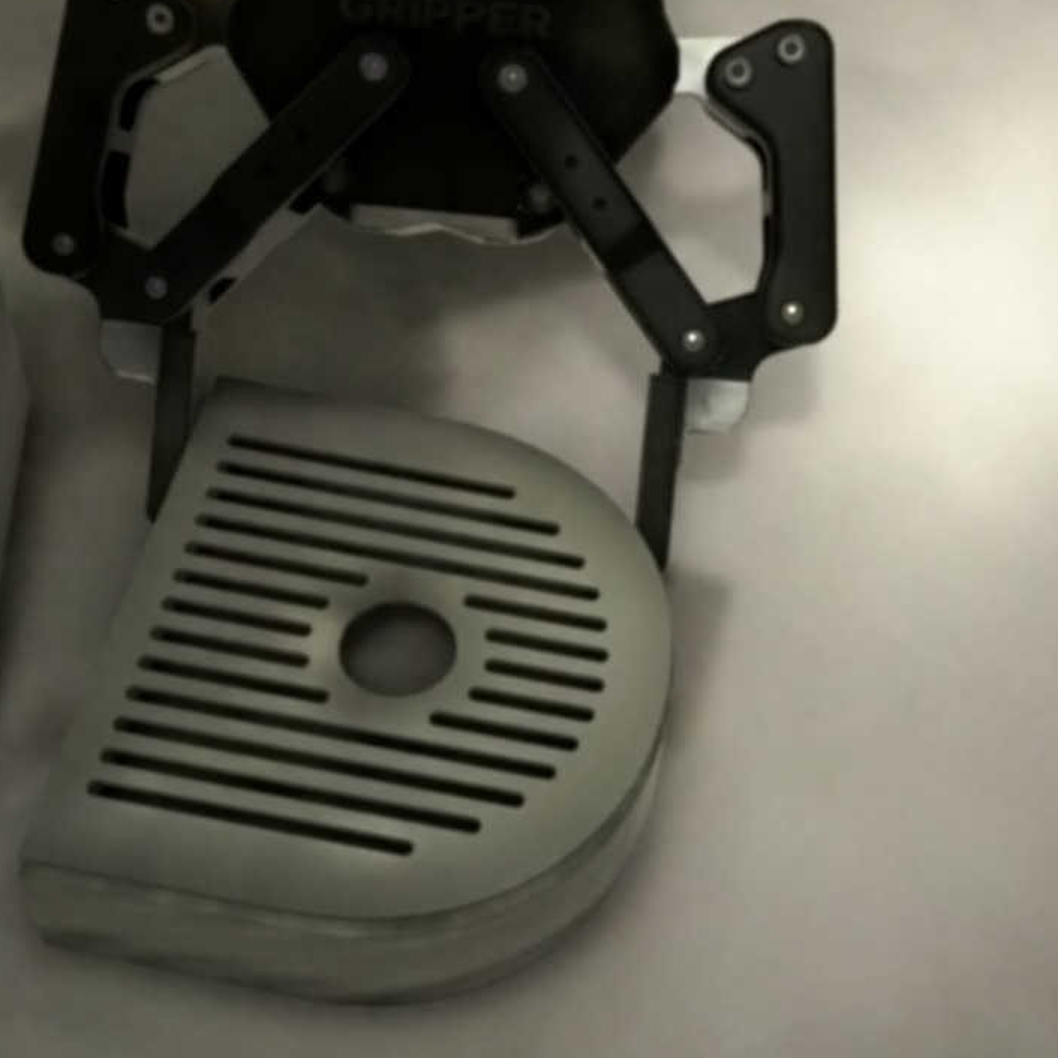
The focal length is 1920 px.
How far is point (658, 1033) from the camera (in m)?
0.330
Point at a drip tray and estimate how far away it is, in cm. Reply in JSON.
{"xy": [147, 926], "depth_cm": 31.8}
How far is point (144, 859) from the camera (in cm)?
31.2
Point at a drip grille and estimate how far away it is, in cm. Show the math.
Pixel: (577, 799)
Endpoints: (116, 616), (659, 724)
Size in pixels = √((659 − 116)² + (724 − 616)²) = 554 px
Actual size ≈ 9.7 cm
Depth = focal length × actual size / size in pixels = 1920 × 9.7 / 554 = 33.6 cm
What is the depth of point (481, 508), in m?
0.357
